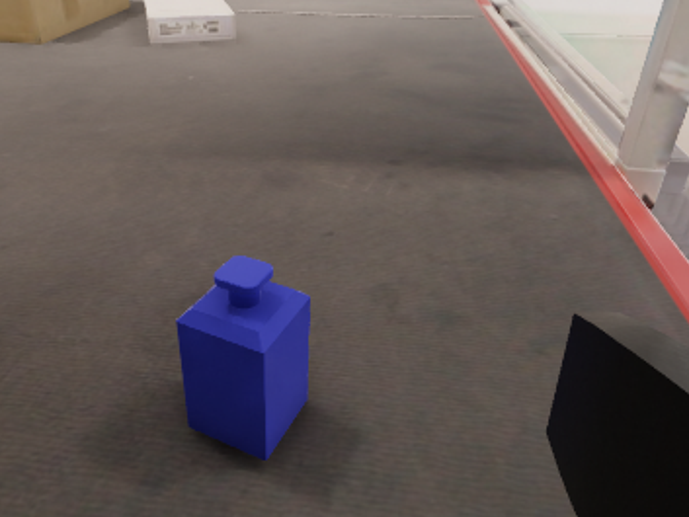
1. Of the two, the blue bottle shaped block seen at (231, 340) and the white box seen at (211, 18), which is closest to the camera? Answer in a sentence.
The blue bottle shaped block is closest.
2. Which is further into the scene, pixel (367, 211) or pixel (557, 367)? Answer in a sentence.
Pixel (367, 211) sits farther back.
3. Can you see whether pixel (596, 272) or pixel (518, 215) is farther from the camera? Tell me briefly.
pixel (518, 215)
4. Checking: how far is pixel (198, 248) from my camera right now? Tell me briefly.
Roughly 17 in.
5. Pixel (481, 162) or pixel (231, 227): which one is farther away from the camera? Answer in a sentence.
I think pixel (481, 162).
